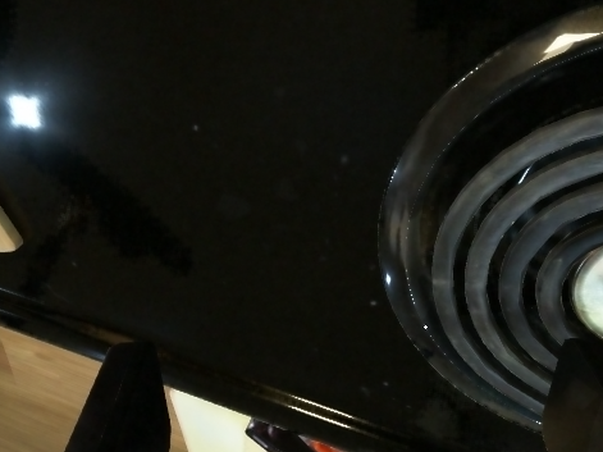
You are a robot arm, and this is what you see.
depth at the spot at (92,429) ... 0.067 meters
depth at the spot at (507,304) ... 0.194 meters
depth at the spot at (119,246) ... 0.271 meters
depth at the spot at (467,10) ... 0.159 meters
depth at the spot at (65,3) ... 0.205 meters
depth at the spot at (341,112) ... 0.192 meters
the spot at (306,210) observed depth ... 0.221 meters
